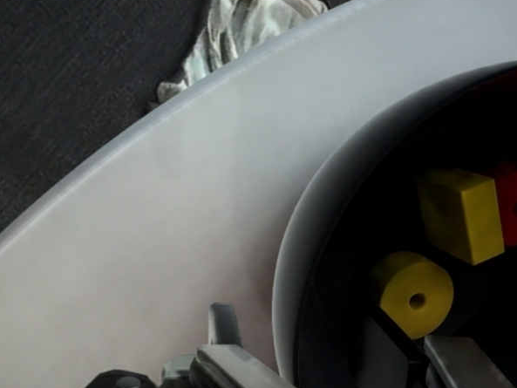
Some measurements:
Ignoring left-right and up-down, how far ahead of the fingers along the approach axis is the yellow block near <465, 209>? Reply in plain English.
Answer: In the gripper's forward direction, the gap from the tips to the yellow block near <465, 209> measures 52 millimeters.
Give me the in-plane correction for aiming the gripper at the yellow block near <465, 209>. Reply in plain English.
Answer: Lining up the fingers on the yellow block near <465, 209> means moving them 77 millimeters right and 24 millimeters up.
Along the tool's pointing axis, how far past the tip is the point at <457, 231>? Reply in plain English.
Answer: Looking down the gripper's axis, the fingertips are behind the point at <457, 231> by 59 millimeters.
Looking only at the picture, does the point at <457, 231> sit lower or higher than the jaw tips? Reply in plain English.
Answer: The point at <457, 231> is higher in the picture.
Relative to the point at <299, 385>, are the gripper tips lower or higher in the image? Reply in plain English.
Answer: In the image, the gripper tips appear higher than the point at <299, 385>.
